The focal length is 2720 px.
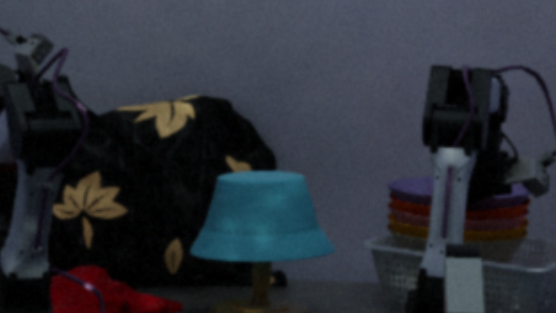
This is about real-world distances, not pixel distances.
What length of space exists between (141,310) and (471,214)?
0.565 meters

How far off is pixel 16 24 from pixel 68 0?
0.326ft

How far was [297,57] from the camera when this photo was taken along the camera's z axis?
4.748 meters

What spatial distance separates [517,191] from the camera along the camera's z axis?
15.190ft

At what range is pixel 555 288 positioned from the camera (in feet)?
14.663

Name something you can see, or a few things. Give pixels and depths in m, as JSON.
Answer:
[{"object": "white plastic bin", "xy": [512, 301], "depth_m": 4.426}, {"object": "turquoise hat", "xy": [246, 228], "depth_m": 4.309}]

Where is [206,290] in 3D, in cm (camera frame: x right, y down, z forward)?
(-12.1, 22.9, 464.4)

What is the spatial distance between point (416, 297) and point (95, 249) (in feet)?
2.520

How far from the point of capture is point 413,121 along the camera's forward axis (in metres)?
4.760

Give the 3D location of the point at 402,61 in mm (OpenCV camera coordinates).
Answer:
(217, -166, 4744)

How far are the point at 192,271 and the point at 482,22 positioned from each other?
2.189 feet

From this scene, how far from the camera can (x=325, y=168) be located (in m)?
4.776

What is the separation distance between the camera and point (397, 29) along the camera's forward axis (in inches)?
186.46

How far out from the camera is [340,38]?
4.741 meters

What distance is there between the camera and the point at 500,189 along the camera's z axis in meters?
4.397
